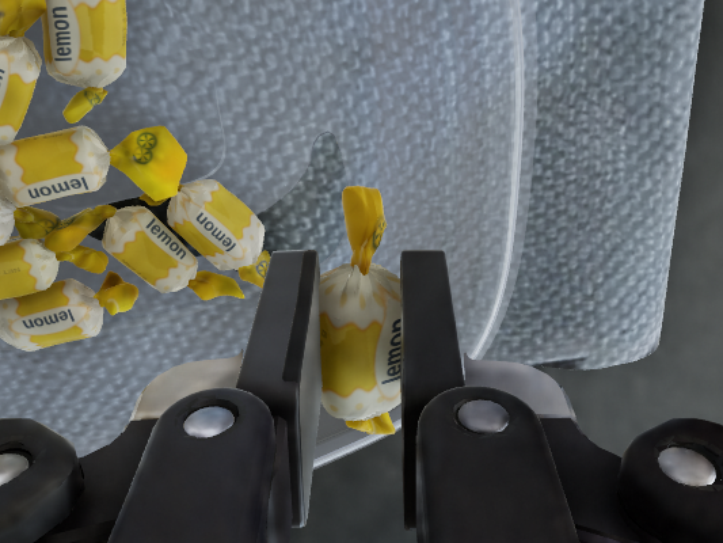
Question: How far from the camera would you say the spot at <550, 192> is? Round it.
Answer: I'd say 0.22 meters.

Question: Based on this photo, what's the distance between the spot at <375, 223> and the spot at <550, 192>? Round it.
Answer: Straight line: 0.13 meters.

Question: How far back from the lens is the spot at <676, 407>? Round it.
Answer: 0.29 meters, roughly.

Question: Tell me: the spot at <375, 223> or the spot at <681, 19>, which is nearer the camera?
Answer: The spot at <375, 223>.

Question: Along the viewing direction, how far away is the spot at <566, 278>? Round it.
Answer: Somewhere near 0.23 meters.

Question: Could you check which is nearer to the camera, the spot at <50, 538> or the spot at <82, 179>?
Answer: The spot at <50, 538> is nearer.

